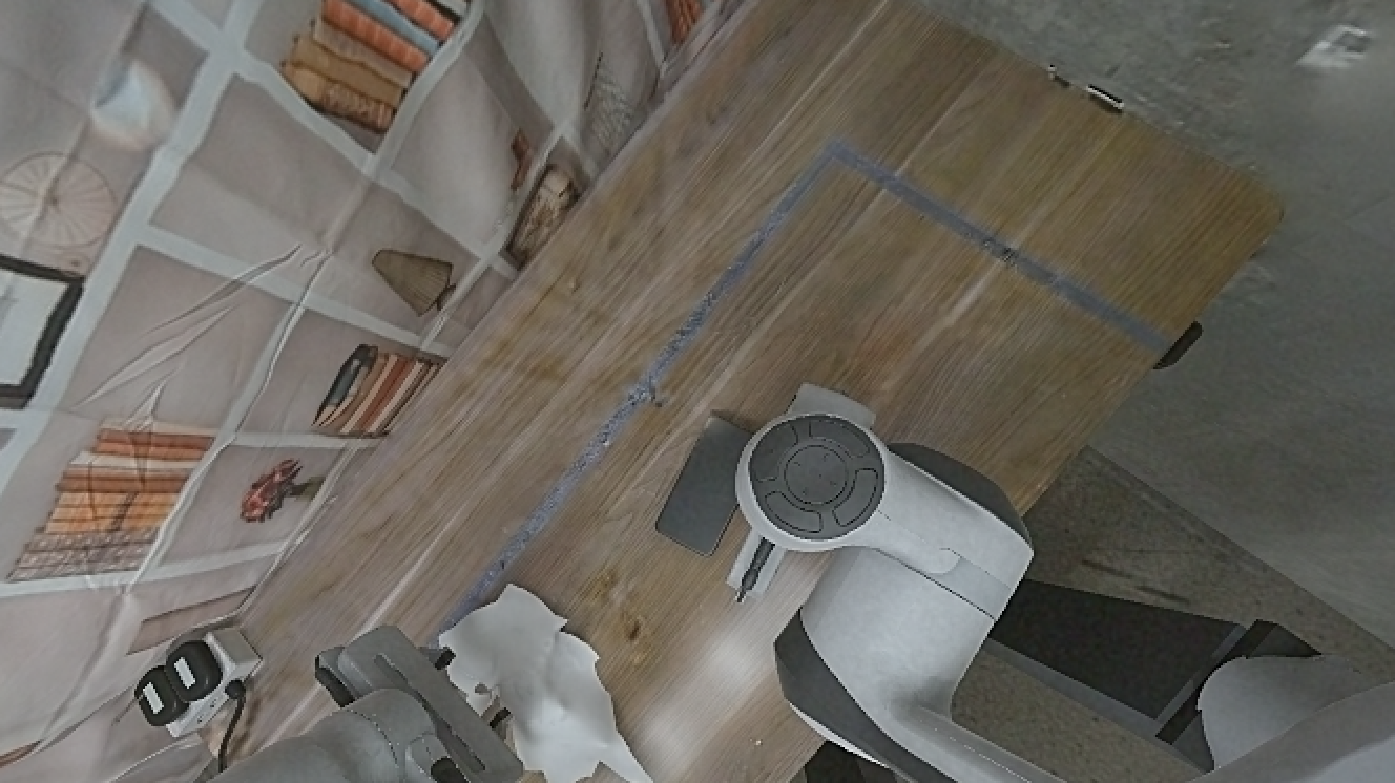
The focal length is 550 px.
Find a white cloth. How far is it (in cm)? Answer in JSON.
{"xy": [549, 676], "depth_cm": 70.9}
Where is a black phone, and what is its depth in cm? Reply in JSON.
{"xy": [709, 513], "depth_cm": 69.3}
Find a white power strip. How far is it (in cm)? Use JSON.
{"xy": [181, 681], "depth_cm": 76.9}
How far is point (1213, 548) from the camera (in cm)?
135.2
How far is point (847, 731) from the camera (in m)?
0.299
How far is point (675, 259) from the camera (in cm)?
78.0
